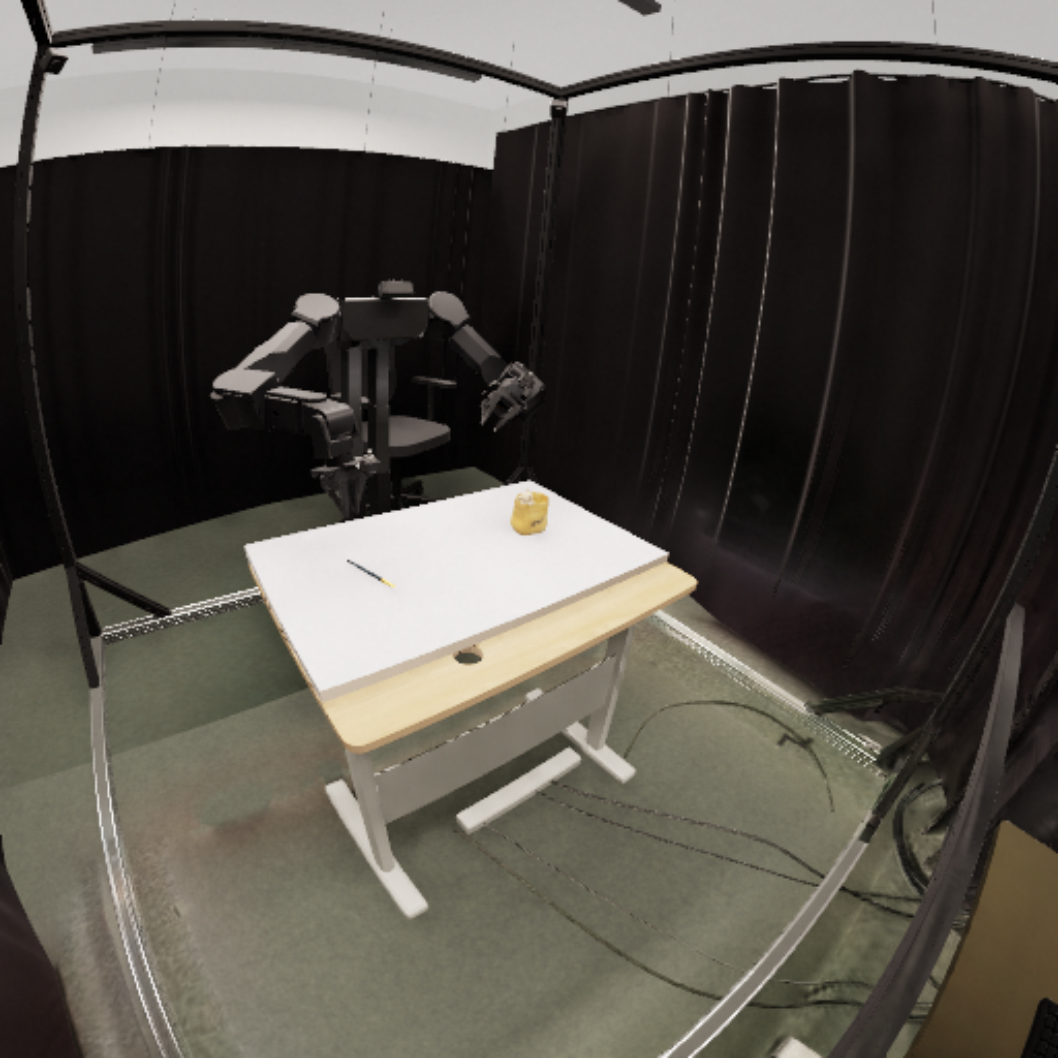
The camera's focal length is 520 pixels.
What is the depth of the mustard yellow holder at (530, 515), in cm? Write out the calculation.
Actual size ≈ 9.8 cm
Opposite edges: (527, 534), (531, 492)
Size in pixels = √((531 - 527)² + (534 - 492)²) = 42 px
Distance from the camera = focal length · actual size / size in pixels = 520 · 9.8 / 42 = 121.3 cm
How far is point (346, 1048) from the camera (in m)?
0.610
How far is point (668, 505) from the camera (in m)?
2.332
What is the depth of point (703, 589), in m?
2.174
